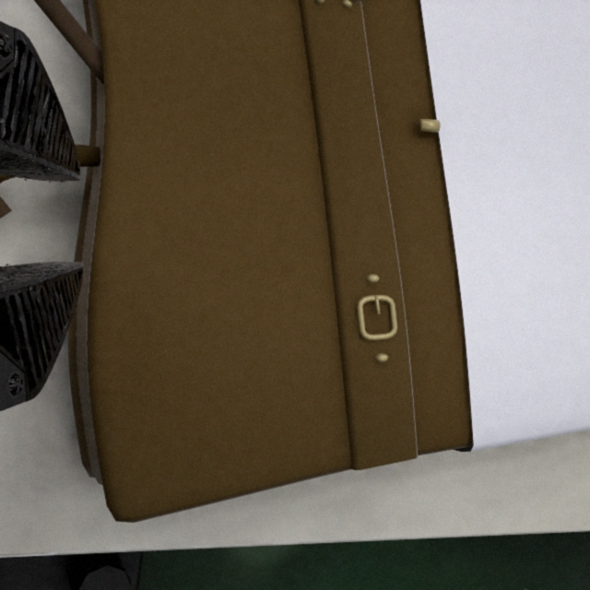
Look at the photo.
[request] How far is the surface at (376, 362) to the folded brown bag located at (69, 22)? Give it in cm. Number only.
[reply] 16.8
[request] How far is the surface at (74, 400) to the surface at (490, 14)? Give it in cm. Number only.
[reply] 24.7
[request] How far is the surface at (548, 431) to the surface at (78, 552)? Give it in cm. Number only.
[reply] 21.2
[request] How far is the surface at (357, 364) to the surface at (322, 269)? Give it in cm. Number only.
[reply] 4.0
